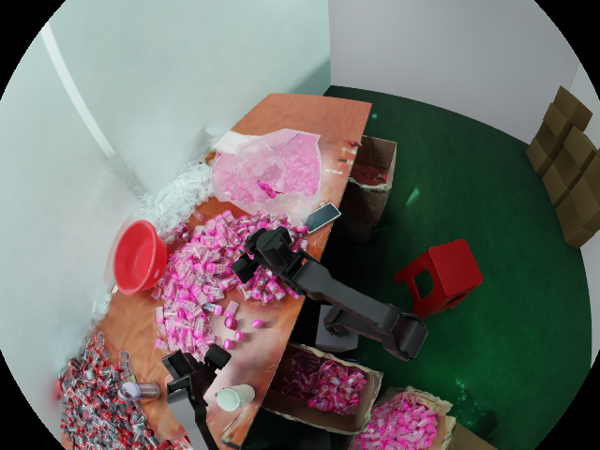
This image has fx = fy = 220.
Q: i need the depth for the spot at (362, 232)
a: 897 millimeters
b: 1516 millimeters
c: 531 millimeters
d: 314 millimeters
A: b: 1516 millimeters
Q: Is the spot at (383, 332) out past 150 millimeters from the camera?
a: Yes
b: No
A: a: Yes
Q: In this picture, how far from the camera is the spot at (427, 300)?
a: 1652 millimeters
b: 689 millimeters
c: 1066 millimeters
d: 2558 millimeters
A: c: 1066 millimeters
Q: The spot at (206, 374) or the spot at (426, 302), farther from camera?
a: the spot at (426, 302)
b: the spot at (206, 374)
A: a: the spot at (426, 302)
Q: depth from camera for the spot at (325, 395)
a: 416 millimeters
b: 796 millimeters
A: b: 796 millimeters
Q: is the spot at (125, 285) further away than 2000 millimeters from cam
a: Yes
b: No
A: b: No
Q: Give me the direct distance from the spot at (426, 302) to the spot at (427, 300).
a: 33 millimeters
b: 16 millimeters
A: b: 16 millimeters
